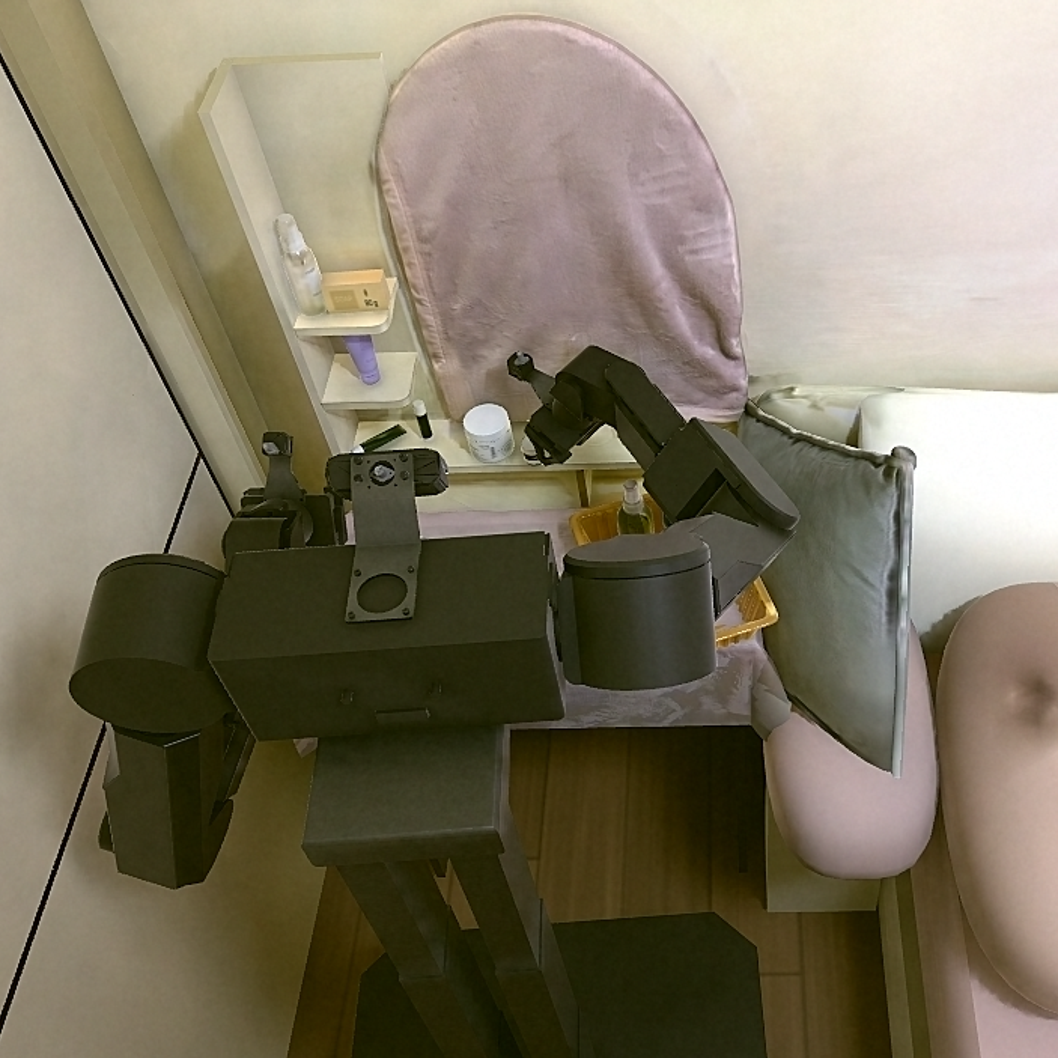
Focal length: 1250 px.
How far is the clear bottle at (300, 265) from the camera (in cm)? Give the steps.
Physical size ≈ 13.5 cm
Endpoints: (283, 214), (317, 315)
Size in pixels = √((317 − 283)² + (315 − 214)²) = 107 px
Depth = focal length × physical size / size in pixels = 1250 × 13.5 / 107 = 157.7 cm
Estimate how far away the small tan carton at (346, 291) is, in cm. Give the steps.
Physical size ≈ 8.0 cm
Endpoints: (322, 293), (388, 289)
Size in pixels = √((388 − 322)² + (293 − 289)²) = 66 px
Depth = focal length × physical size / size in pixels = 1250 × 8.0 / 66 = 151.5 cm
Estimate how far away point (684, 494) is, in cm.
138.1
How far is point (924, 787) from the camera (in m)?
1.622
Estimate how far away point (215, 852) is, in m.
1.351
